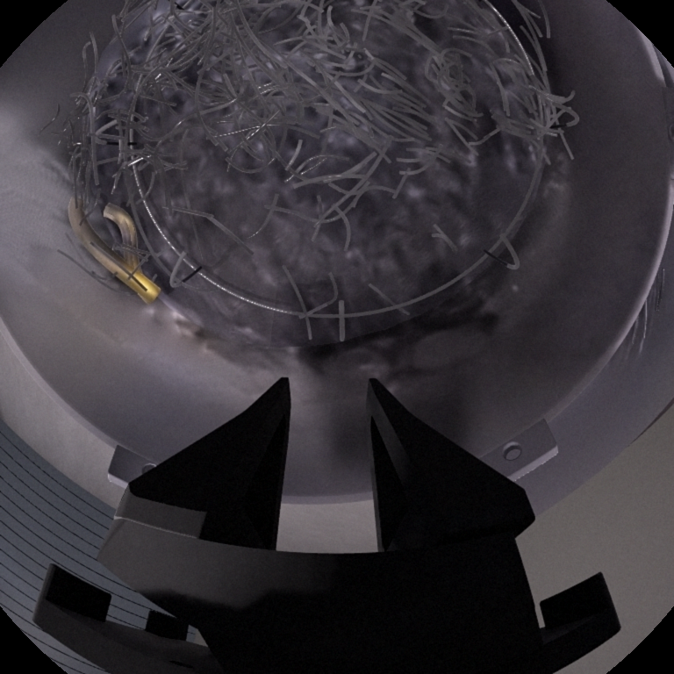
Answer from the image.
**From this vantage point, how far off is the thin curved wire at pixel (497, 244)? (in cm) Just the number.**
15.7

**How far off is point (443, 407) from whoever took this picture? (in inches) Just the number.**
7.0

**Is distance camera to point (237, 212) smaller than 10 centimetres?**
no

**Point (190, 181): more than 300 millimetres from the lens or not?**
no

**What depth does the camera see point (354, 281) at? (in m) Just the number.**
0.189

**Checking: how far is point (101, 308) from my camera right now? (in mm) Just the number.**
155

